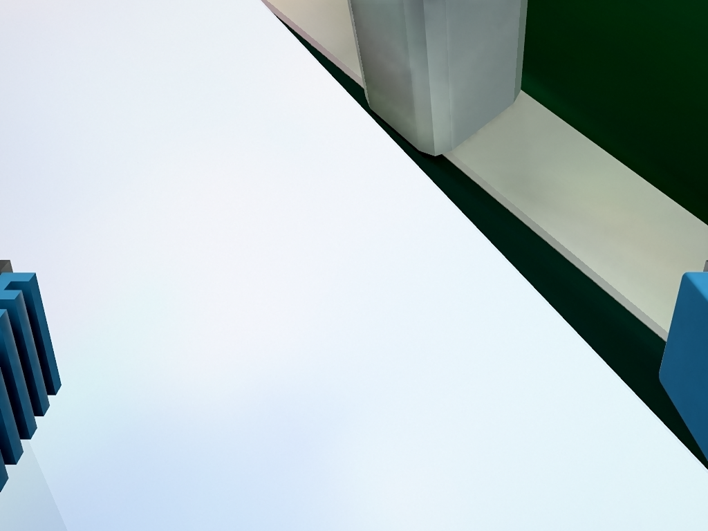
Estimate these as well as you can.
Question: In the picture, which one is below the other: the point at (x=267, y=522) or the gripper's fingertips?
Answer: The point at (x=267, y=522).

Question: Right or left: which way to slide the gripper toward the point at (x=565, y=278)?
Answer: Right.

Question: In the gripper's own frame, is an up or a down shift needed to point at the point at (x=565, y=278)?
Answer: Down.

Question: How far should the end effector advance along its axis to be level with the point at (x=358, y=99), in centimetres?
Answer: 19.5 cm.

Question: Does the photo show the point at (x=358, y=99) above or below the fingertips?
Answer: Above.

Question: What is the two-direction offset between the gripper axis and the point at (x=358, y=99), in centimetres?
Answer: Right 0.1 cm, down 2.6 cm.

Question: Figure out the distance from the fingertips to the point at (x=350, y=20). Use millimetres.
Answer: 228 mm.

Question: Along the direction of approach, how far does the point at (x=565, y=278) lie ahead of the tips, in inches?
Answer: 4.8 in.

